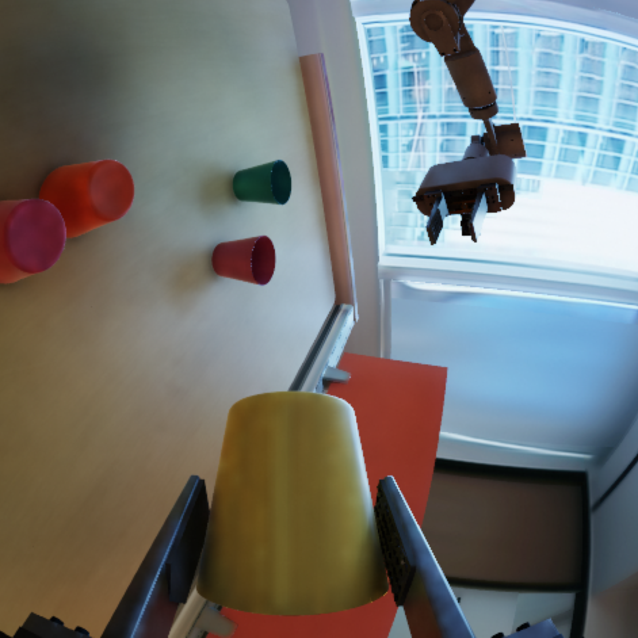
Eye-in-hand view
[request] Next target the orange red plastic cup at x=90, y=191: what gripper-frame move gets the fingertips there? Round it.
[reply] Left: 17 cm, up: 16 cm, forward: 13 cm
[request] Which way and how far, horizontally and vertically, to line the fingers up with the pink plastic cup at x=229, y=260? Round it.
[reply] Left: 10 cm, up: 10 cm
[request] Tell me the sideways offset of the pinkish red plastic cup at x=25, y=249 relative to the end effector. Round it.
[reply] Left: 19 cm
